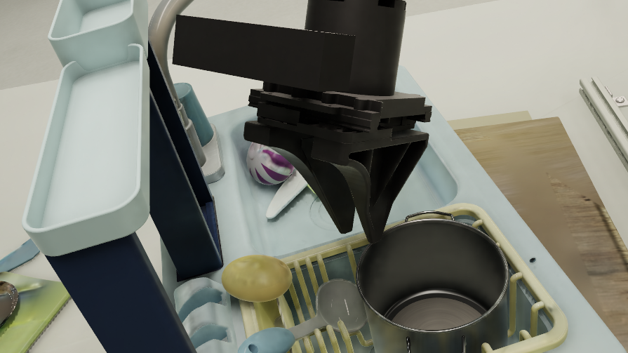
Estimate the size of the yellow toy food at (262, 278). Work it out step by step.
Physical span ~ 4.9 cm
Edges: (221, 278), (291, 278)
Apparent span = 291 - 221 = 70 px
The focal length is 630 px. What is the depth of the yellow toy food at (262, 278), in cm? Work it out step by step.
Depth = focal length * physical span / apparent span = 630 * 4.9 / 70 = 44.1 cm
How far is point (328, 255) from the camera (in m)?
0.458
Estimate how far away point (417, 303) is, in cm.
46.9
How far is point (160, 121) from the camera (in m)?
0.403
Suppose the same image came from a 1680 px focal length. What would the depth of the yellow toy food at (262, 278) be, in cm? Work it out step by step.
Depth = focal length * physical span / apparent span = 1680 * 4.9 / 70 = 117.6 cm
